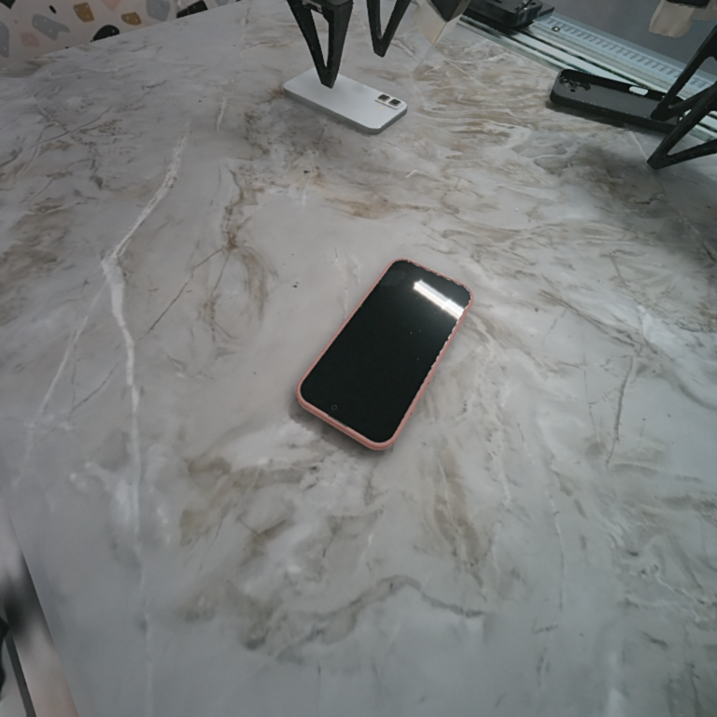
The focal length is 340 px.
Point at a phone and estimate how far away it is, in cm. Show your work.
Pixel: (382, 361)
Edge pixels: (346, 323), (430, 371)
Apparent size = √((430 − 346)² + (371 − 323)²) = 97 px
True size ≈ 7.0 cm
Depth = focal length × true size ÷ apparent size = 340 × 7.0 ÷ 97 = 24.5 cm
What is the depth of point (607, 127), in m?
0.397
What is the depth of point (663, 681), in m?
0.168
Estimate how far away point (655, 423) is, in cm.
23.0
